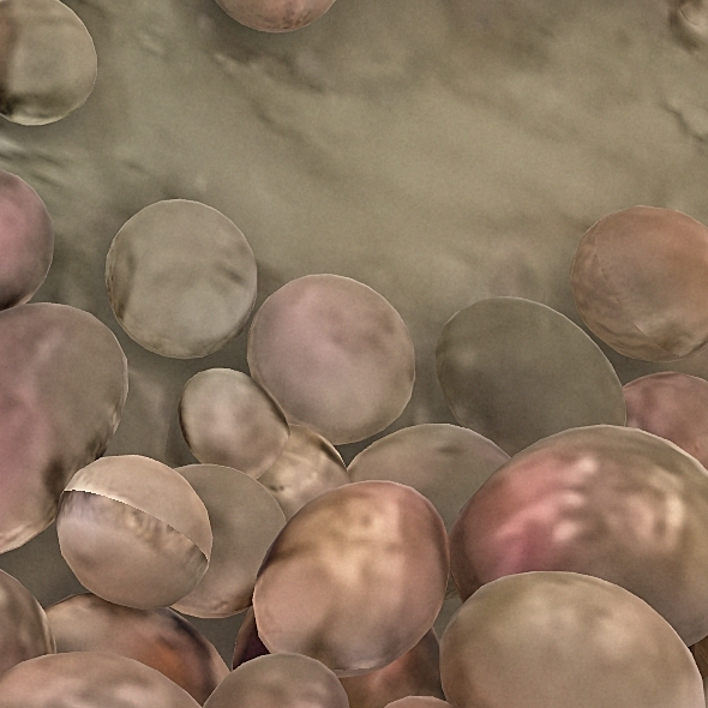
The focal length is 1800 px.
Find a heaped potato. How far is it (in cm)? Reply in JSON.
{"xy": [166, 532], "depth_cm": 39.0}
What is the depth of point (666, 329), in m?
0.521
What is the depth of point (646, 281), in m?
0.518
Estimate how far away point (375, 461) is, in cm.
46.1
